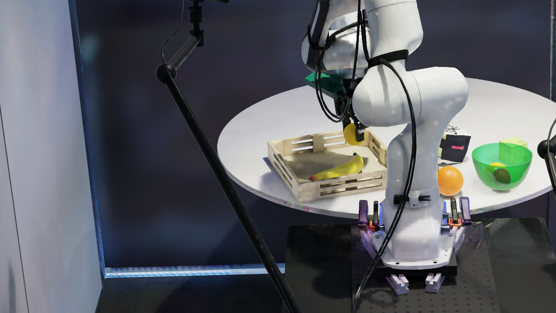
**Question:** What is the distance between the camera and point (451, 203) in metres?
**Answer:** 3.50 meters

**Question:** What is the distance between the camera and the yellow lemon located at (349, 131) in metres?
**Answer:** 3.84 meters

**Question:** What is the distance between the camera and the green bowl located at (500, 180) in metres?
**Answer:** 3.70 meters

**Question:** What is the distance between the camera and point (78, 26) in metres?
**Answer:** 4.68 meters

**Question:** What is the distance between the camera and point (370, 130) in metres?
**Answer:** 4.01 meters

